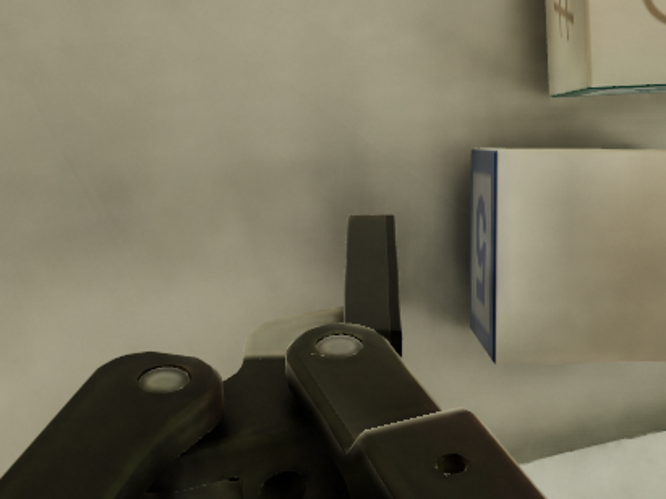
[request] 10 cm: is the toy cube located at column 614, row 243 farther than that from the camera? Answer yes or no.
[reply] yes
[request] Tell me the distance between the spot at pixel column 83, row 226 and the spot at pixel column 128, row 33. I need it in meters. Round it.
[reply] Approximately 0.03 m.
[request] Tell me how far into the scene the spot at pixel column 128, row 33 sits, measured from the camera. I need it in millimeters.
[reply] Maybe 181 mm.
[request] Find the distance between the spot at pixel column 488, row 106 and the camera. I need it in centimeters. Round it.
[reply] 18 cm from the camera.
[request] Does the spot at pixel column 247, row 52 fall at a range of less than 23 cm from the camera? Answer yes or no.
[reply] yes
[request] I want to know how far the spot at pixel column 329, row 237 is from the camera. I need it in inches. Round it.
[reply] 7 in.
